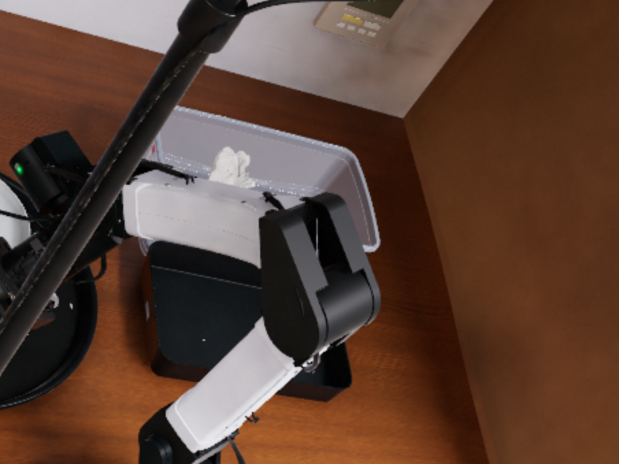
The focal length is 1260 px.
Where along the depth axis is the spot at column 6, row 414, counting from the camera?
A. 50 centimetres B. 138 centimetres C. 83 centimetres D. 30 centimetres
B
How far from the camera would you say the spot at column 108, row 381 is?
A. 217 centimetres B. 100 centimetres C. 147 centimetres
C
Okay, the spot at column 473, row 222 versus the spot at column 144, row 437: which one's closer to the camera?
A. the spot at column 473, row 222 B. the spot at column 144, row 437
B
Hey, which is nearer the camera, the spot at column 415, row 386 or the spot at column 288, row 93?
A. the spot at column 288, row 93 B. the spot at column 415, row 386
B
does the spot at column 566, row 418 exceed 400 centimetres in distance from the camera
A. Yes B. No
B
In the actual world, the spot at column 108, row 381 is how far from the spot at column 473, row 222?
A. 64 centimetres B. 19 centimetres C. 35 centimetres
A
